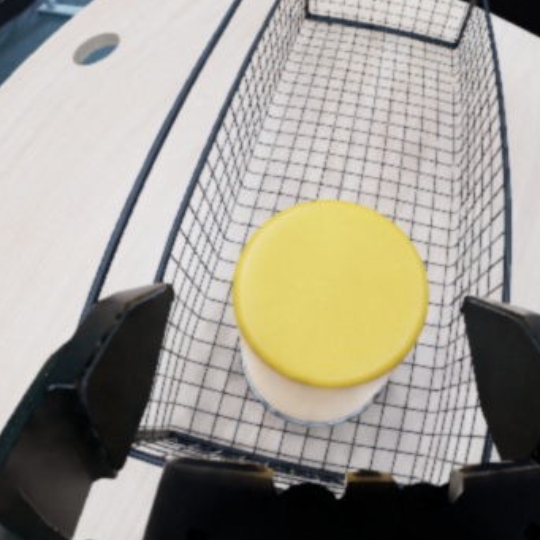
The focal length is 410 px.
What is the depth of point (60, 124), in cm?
29.5
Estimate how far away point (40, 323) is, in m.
0.239
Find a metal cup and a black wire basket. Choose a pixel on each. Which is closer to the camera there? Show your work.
Metal cup: pixel (347, 311), depth: about 11.5 cm
Black wire basket: pixel (231, 452), depth: about 20.9 cm
Compare the depths: 11.5 < 20.9
Closer: metal cup
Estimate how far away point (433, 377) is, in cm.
22.3
